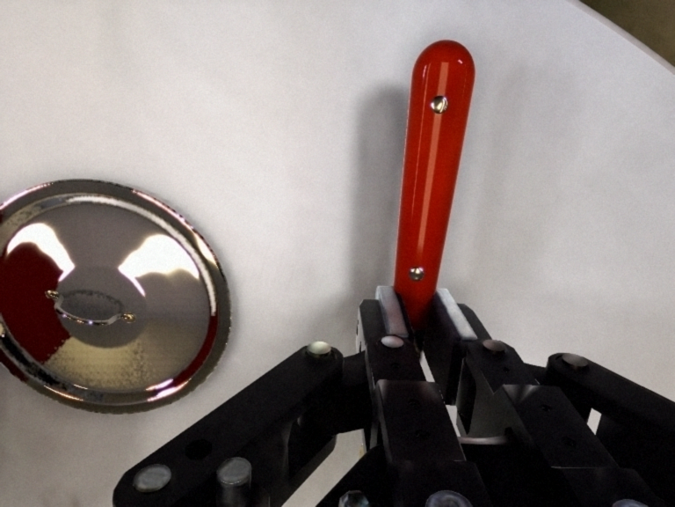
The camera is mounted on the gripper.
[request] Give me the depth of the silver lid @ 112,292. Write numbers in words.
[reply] Seven inches.
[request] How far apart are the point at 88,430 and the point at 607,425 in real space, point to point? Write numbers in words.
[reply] Eight inches.
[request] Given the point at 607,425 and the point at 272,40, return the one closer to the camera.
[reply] The point at 607,425.
